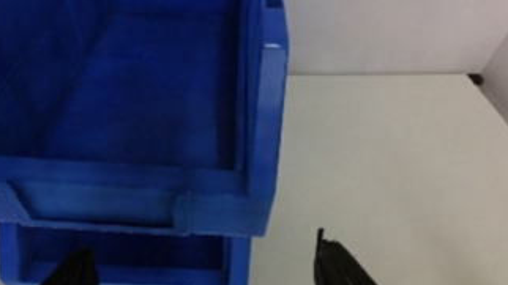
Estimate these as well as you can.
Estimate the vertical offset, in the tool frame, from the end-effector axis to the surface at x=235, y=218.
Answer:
0.043 m down
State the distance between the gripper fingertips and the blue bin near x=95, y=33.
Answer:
approximately 0.265 m
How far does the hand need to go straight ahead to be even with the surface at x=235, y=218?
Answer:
approximately 0.058 m
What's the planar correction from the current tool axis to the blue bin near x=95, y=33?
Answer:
0.100 m to the left; 0.020 m down
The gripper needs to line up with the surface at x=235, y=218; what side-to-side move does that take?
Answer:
0.010 m to the right
